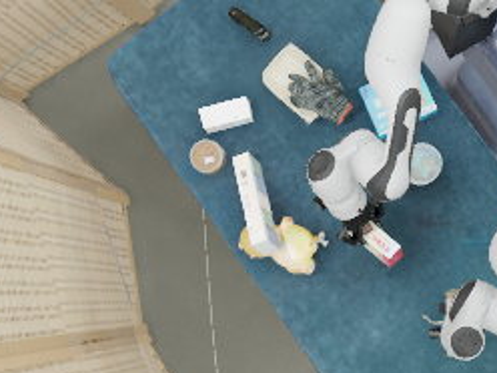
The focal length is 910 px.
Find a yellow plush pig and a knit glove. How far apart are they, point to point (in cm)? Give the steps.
Yellow plush pig: at (303, 241), depth ~ 230.2 cm
Knit glove: at (321, 101), depth ~ 232.2 cm
Offset across the image ~ 36.1 cm
Depth offset = 232.2 - 230.2 = 2.0 cm
Distance = sqrt(offset across the image**2 + depth offset**2) = sqrt(36.1**2 + 2.0**2) = 36.2 cm
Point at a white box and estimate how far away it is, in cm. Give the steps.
Position in the image: (239, 113)
Edges: (202, 121), (250, 108)
Size in the image = sqrt((250 - 202)**2 + (121 - 108)**2) = 50 px
Actual size ~ 12.8 cm
Distance from the camera = focal length * actual size / size in the image = 910 * 12.8 / 50 = 233.0 cm
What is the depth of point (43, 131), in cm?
308.5
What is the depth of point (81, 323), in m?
2.584
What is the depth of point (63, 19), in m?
2.868
